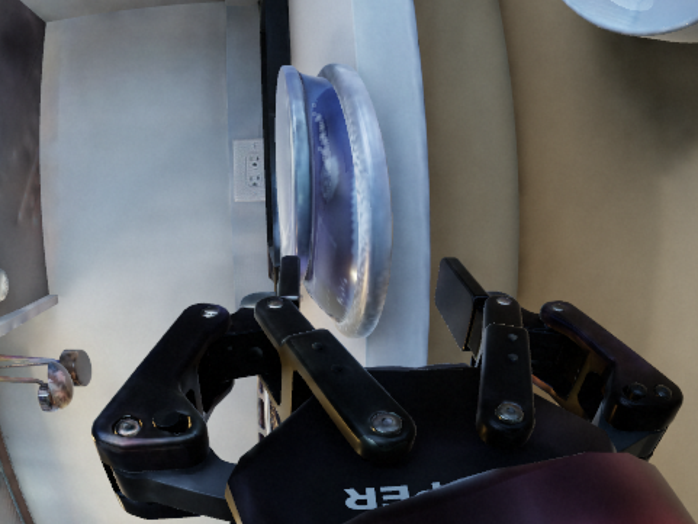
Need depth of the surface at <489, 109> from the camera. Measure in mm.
About 349 millimeters.
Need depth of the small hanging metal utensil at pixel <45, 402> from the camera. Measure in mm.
About 521 millimeters.
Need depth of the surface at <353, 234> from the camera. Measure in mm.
About 185 millimeters.
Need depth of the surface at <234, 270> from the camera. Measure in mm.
About 826 millimeters.
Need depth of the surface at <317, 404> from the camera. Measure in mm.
About 88 millimeters.
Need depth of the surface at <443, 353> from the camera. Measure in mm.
About 372 millimeters.
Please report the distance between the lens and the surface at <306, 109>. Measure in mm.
It's 218 millimeters away.
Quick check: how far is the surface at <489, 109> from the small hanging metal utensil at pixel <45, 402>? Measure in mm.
Roughly 723 millimeters in a straight line.
